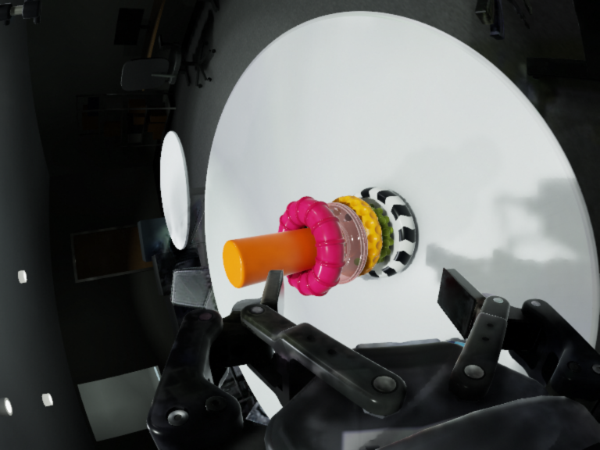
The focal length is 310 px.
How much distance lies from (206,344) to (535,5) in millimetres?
1554

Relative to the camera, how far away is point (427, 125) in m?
0.291

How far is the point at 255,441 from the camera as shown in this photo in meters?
0.064

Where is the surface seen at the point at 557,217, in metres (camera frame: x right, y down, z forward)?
(0.214, -0.006, 0.197)

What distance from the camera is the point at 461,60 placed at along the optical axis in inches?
9.59

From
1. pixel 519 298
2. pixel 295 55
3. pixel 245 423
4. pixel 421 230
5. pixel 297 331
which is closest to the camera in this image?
pixel 245 423

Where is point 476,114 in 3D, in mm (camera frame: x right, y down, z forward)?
(164, -103, 245)

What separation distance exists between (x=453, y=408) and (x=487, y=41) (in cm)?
151.4

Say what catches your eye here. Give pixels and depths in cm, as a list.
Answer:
- pink ring [308,213]: 27.3 cm

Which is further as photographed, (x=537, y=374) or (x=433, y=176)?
(x=433, y=176)

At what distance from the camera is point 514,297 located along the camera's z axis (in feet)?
0.773

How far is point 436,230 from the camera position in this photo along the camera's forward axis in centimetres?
30.1

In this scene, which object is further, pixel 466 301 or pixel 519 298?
pixel 519 298

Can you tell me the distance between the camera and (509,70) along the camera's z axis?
988 millimetres

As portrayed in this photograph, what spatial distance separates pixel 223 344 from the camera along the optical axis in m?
0.104

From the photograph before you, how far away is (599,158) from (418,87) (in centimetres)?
109.7

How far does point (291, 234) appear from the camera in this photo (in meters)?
0.272
